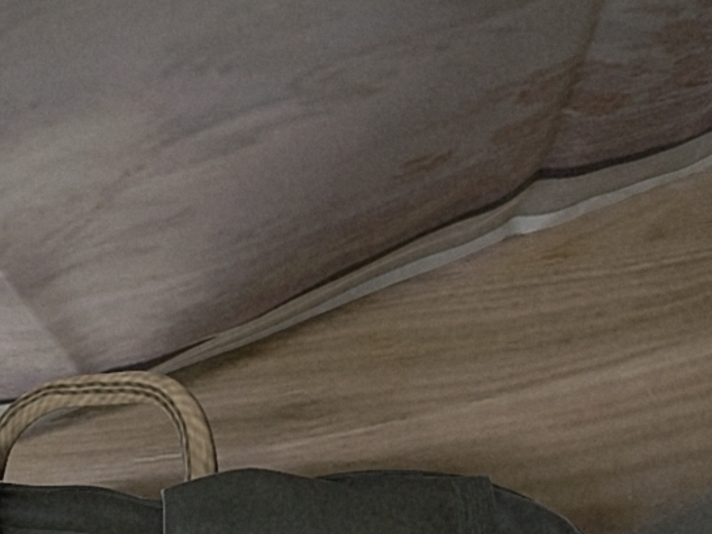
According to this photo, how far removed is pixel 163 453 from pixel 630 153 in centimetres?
30.3

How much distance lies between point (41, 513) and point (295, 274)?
0.435 ft

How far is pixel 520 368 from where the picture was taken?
239 mm

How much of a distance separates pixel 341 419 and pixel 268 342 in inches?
2.43

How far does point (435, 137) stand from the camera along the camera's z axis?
0.562 ft

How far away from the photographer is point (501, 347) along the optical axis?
24.9 centimetres

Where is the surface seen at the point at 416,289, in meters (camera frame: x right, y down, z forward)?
(0.034, 0.012, 0.280)

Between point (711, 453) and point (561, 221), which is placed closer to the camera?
point (711, 453)

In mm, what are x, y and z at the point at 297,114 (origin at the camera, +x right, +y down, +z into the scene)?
(-16, -44, 139)

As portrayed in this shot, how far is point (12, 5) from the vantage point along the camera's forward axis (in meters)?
0.097

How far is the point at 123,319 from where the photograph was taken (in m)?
0.177

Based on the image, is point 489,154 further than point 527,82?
Yes

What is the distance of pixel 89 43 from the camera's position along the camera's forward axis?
111mm

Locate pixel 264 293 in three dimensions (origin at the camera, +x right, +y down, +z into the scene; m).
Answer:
(-0.037, 0.010, 0.200)

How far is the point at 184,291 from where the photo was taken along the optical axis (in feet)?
0.572

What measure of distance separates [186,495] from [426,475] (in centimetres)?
5.0

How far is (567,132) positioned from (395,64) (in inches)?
5.06

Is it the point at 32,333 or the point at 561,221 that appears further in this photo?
the point at 561,221

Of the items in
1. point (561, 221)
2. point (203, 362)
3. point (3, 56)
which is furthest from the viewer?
point (561, 221)

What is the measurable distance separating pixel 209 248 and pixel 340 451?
113mm

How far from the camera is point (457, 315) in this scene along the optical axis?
0.265 meters

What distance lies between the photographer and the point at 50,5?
101mm

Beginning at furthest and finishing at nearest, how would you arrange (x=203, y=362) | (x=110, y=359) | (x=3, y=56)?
(x=203, y=362), (x=110, y=359), (x=3, y=56)
